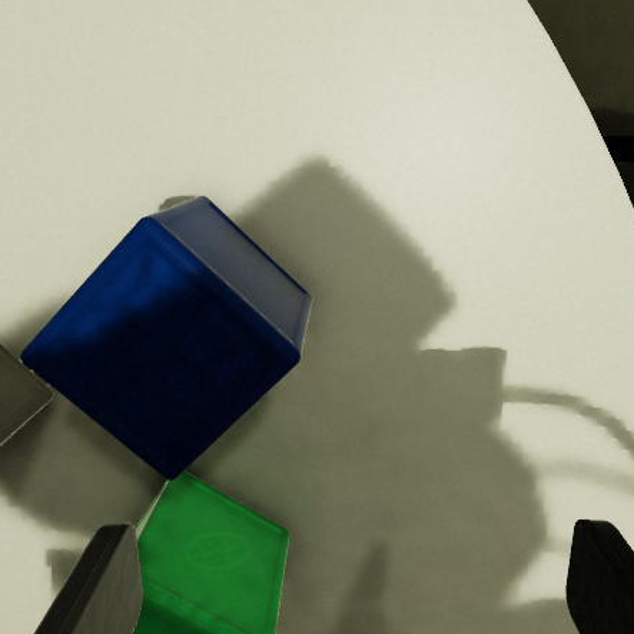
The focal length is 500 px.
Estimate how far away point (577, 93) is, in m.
0.16
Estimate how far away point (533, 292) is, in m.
0.18
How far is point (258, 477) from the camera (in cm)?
19.6
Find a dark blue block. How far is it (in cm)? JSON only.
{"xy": [156, 298], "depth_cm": 12.4}
